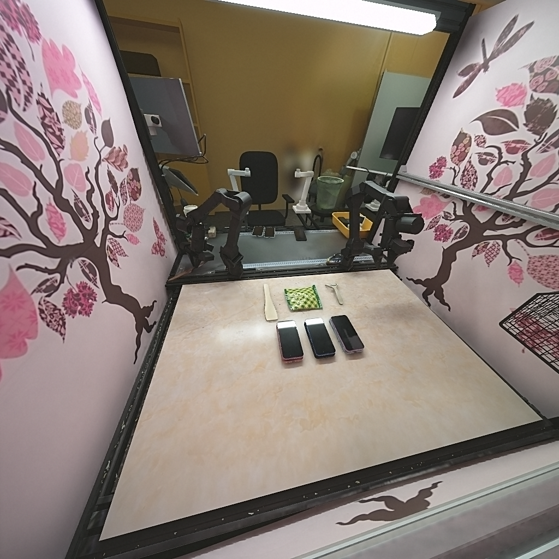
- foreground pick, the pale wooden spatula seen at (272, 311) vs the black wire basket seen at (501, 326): black wire basket
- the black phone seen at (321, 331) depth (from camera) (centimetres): 65.9
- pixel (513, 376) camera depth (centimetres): 61.1
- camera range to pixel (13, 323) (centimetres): 29.1
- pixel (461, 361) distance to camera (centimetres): 62.7
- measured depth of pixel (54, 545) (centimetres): 32.4
